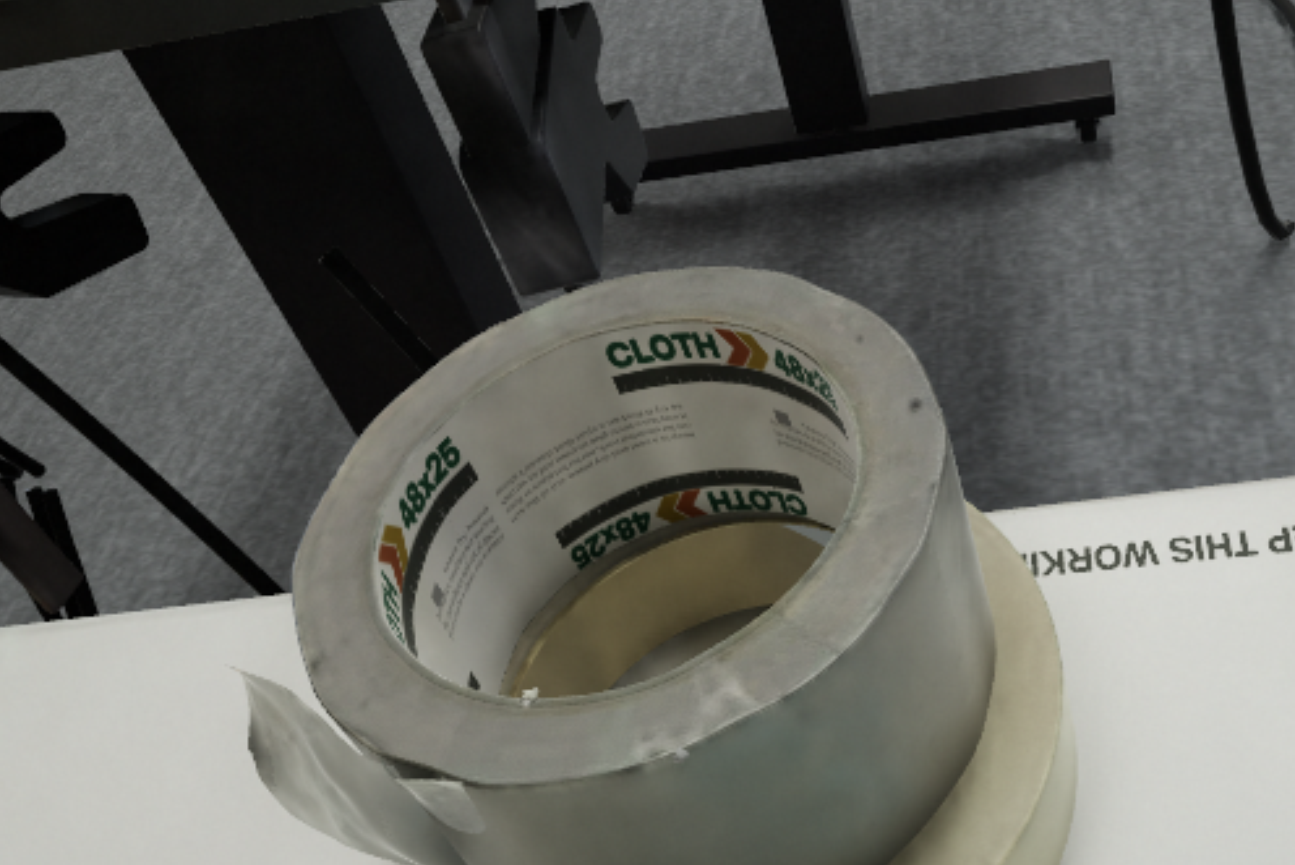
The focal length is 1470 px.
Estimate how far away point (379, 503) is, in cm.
23.0
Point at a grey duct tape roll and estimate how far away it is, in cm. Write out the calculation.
Location: (434, 597)
Edge pixels: (355, 442), (965, 769)
Apparent size = √((965 - 355)² + (769 - 442)²) = 692 px
Actual size ≈ 11.1 cm
Depth = focal length × actual size / apparent size = 1470 × 11.1 / 692 = 23.6 cm
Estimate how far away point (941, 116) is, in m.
1.558
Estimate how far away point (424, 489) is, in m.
0.241
